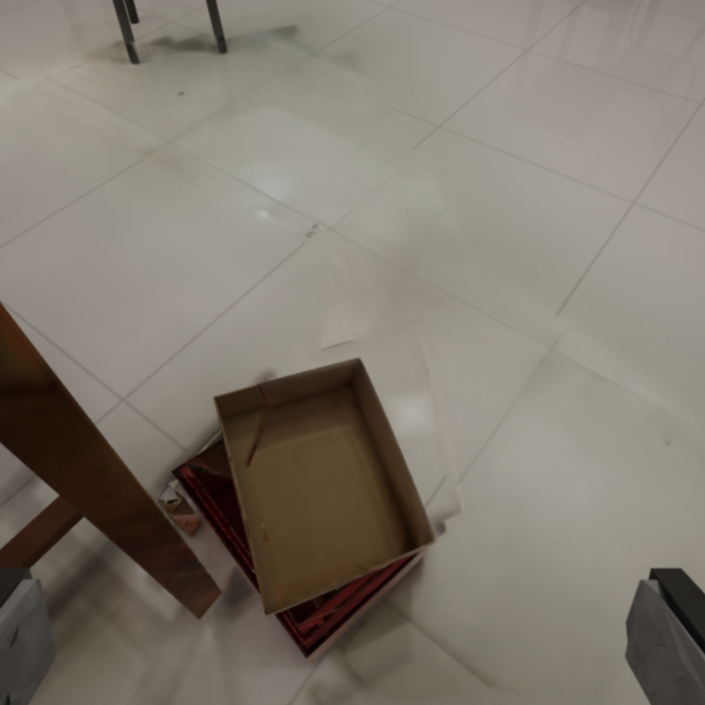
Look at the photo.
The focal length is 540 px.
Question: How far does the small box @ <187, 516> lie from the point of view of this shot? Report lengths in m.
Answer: The small box @ <187, 516> sits about 0.873 m away.

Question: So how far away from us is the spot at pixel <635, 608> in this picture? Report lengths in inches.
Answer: I'd estimate 3.0 in.

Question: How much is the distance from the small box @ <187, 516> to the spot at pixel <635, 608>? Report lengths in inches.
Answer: About 34.8 in.

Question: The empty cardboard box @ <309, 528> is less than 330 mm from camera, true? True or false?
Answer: false

